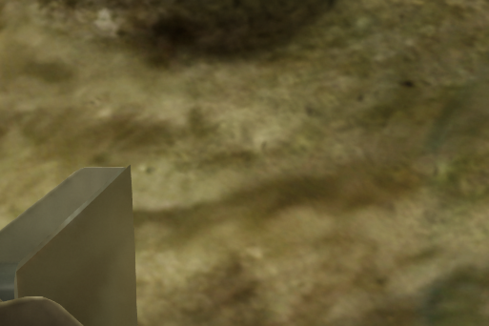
the spot at 285,302 approach depth from the gripper tips ... 13.0 cm
jaw alignment to the spot at 285,302 ... Left 3.5 cm, then down 6.6 cm
